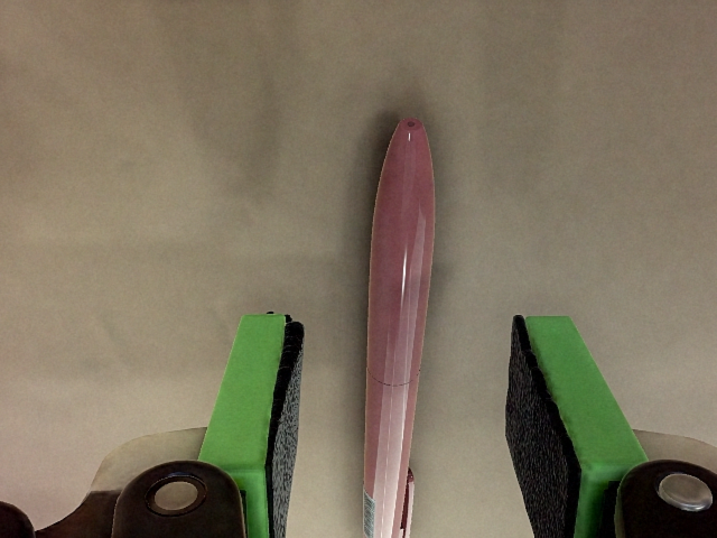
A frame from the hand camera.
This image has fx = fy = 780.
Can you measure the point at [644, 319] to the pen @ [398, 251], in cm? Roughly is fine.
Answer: 6 centimeters
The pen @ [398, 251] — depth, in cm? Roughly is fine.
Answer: 12 centimeters
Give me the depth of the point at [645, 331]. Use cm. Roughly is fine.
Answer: 15 centimeters
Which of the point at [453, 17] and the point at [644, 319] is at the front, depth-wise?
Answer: the point at [453, 17]
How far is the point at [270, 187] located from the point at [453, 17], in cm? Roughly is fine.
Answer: 4 centimeters
